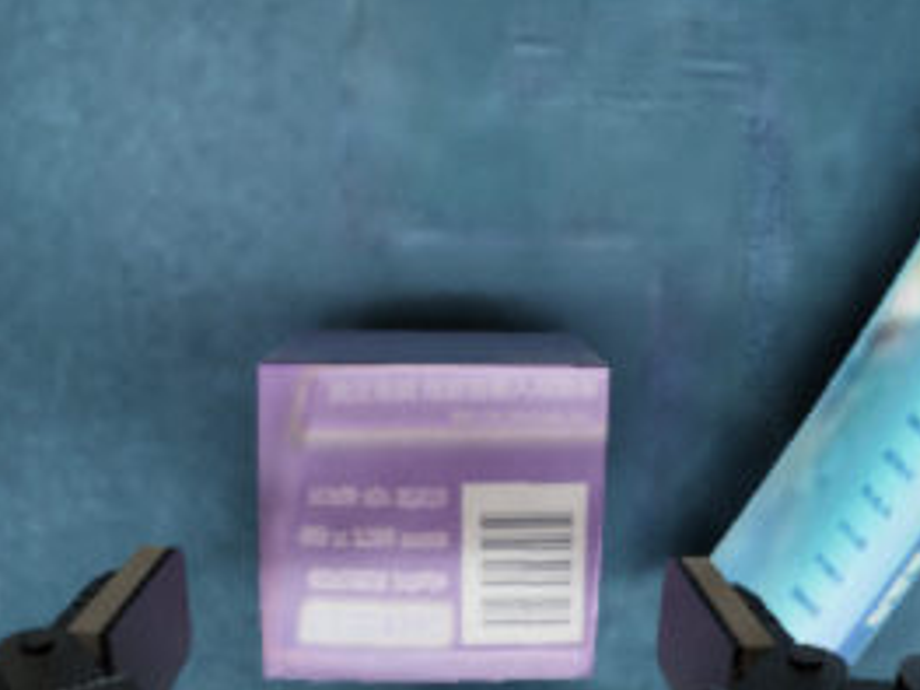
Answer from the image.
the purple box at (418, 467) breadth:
6.7 cm.
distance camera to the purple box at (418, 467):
15.9 cm.
